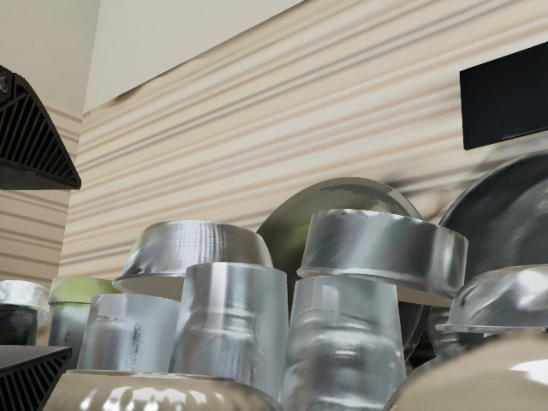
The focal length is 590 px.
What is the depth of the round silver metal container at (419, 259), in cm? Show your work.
Real span ~ 13.4 cm
Edges: (307, 235), (464, 273)
Span in pixels = sqrt((464 - 307)**2 + (273 - 235)**2) = 162 px
Distance = focal length * real span / span in pixels = 590 * 13.4 / 162 = 48.8 cm
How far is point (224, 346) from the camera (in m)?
0.543
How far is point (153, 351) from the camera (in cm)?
70.3
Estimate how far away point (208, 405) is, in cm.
24.6
